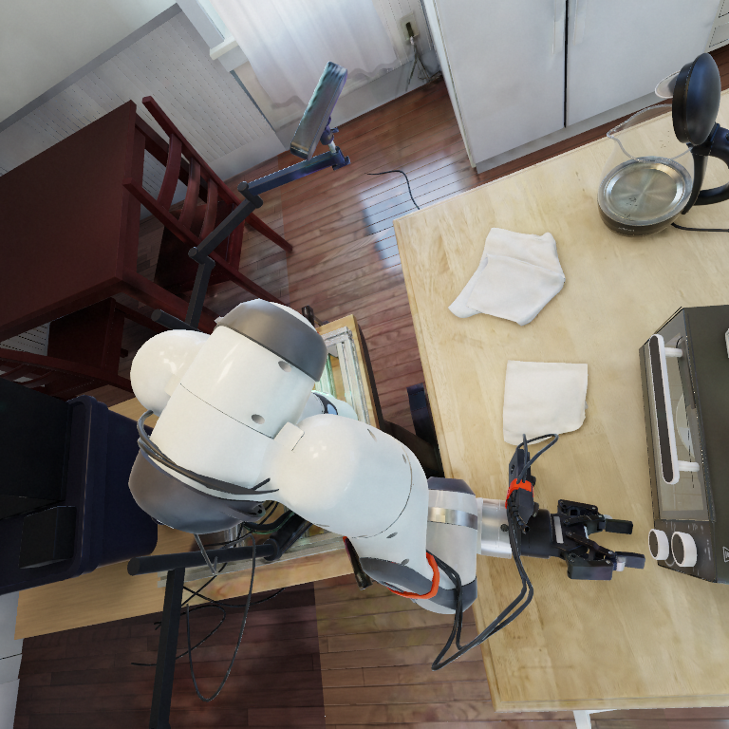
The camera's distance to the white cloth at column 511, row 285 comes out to 922 mm.
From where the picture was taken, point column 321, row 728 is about 1647 mm away.
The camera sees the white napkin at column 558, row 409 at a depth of 813 mm.
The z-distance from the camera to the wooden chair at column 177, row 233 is 1691 mm.
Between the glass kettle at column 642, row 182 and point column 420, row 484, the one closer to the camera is point column 420, row 484.
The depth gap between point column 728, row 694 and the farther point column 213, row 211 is 1247 mm.
